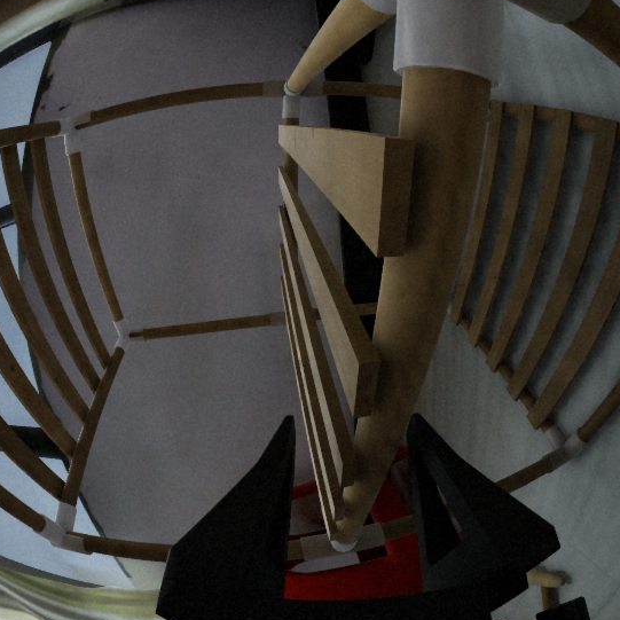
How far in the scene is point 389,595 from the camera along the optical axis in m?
0.393

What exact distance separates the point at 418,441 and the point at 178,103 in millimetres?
382

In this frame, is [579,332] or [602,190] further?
[579,332]

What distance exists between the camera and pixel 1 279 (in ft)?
0.609

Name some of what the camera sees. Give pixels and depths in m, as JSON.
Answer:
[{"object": "wooden slat shelf rack", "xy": [439, 177], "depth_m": 0.050}]

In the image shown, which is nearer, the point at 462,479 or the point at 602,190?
the point at 462,479

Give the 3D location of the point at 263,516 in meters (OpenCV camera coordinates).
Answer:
(-0.012, 0.051, 0.065)

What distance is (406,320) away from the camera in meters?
0.068

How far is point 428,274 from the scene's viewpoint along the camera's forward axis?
0.061 m

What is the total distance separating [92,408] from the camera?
311 millimetres

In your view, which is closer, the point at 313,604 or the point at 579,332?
the point at 313,604

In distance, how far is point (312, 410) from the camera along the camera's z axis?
0.615 ft

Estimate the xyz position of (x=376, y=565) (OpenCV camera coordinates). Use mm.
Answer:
(115, 470, 430)

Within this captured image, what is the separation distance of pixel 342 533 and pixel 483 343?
1.088 ft

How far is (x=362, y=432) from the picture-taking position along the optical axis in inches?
3.93

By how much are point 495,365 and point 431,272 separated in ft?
1.230

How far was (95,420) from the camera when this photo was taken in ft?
0.995

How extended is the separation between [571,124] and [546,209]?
95mm
